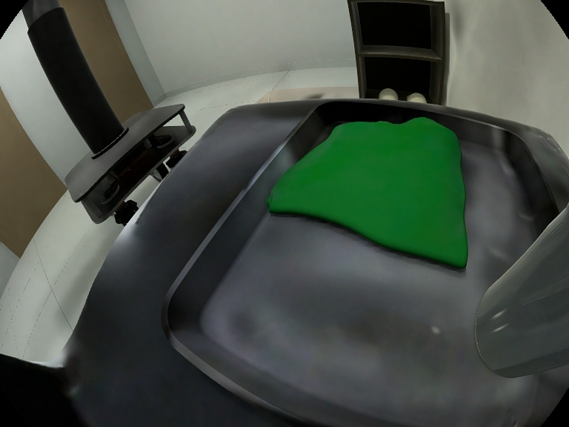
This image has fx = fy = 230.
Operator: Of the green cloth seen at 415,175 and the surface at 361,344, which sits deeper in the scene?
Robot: the green cloth seen at 415,175
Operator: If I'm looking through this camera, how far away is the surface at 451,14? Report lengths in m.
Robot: 0.503 meters
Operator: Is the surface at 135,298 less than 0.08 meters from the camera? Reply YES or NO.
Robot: NO
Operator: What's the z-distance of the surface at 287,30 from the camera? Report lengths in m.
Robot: 1.665 meters
